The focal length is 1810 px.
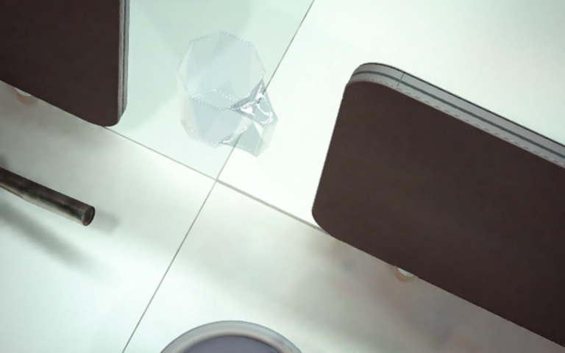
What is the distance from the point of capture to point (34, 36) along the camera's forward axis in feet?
5.238

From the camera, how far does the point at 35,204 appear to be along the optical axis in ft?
5.342

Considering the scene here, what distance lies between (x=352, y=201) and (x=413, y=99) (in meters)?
0.224

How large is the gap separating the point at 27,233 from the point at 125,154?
122 millimetres

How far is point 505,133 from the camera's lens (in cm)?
138.3

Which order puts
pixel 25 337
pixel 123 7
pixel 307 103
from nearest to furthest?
pixel 123 7, pixel 25 337, pixel 307 103

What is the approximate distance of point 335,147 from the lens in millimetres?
1519

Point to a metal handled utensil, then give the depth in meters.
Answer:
[53, 202], 1.616 meters

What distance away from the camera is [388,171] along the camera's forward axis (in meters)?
1.515

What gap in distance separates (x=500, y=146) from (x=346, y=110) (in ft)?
0.446

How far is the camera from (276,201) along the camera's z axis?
1.712m

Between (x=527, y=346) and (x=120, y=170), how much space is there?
41.6cm

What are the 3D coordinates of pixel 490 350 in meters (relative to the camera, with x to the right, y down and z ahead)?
(0.192, 0.161, 1.671)

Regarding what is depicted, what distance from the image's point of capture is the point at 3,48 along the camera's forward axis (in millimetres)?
1649

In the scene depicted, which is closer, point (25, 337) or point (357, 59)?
point (25, 337)

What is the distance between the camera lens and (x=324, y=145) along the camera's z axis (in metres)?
1.740

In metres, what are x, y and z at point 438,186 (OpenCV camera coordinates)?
(0.129, 0.008, 1.497)

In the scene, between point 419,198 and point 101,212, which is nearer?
point 419,198

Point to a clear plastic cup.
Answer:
(233,89)
